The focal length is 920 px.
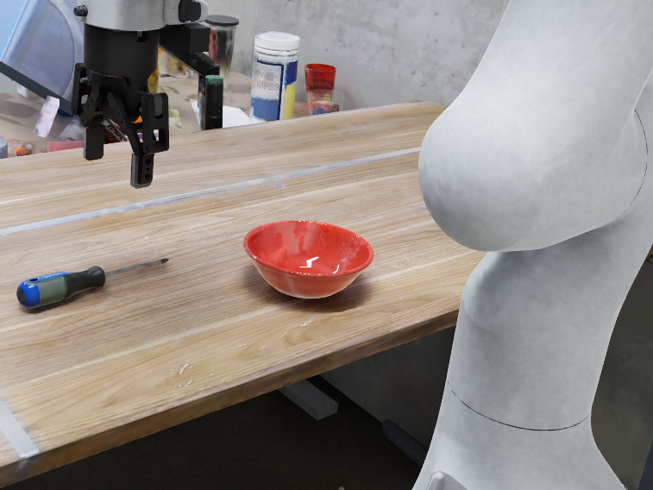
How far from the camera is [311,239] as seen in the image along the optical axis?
1.230 metres

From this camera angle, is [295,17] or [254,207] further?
[295,17]

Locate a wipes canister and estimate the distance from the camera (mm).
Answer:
(271, 77), 2136 mm

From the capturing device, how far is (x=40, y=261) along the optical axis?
116.2 centimetres

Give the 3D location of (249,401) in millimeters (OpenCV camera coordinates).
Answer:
(-208, 425, 2504)

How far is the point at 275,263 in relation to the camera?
1.204 meters

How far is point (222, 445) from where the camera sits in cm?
231.4

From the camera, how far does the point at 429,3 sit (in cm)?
205.6

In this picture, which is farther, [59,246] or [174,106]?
[174,106]

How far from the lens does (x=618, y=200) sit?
0.601 m

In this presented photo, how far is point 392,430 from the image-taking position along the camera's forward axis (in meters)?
2.357

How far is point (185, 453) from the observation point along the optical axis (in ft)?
7.443

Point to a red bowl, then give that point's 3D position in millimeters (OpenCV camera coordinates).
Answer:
(310, 246), at (-21, 2, 1229)

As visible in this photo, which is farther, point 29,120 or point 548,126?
point 29,120

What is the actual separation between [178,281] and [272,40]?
1.086 meters

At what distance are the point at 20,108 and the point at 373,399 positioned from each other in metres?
1.151

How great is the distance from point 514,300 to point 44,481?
1.731 m

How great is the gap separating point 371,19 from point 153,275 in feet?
4.056

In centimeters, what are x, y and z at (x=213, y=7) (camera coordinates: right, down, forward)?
(-33.3, -70.1, 270.8)

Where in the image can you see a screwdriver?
(29, 292)
